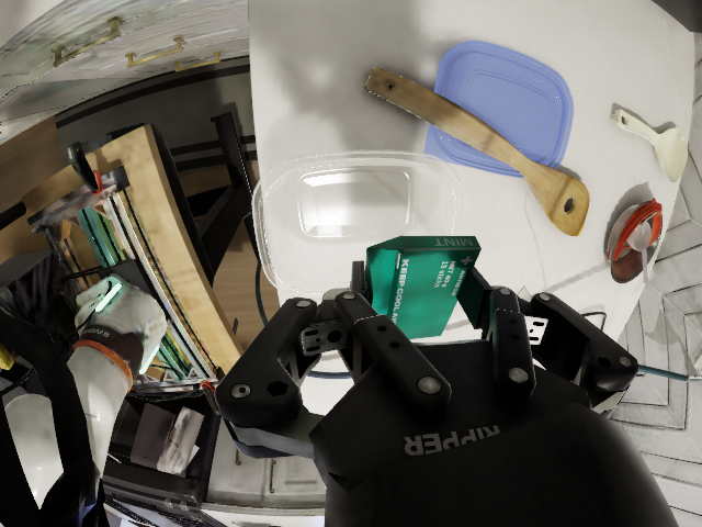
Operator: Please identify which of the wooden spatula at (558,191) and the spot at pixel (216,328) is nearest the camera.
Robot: It looks like the wooden spatula at (558,191) is nearer.
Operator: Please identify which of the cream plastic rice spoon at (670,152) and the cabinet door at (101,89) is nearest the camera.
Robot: It looks like the cream plastic rice spoon is nearer.
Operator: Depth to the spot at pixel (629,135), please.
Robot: It's about 25.2 cm away.
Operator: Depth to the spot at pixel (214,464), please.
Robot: About 98.4 cm from the camera.
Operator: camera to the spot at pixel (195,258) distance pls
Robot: Depth: 51.6 cm.
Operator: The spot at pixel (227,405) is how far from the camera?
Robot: Roughly 7.0 cm.
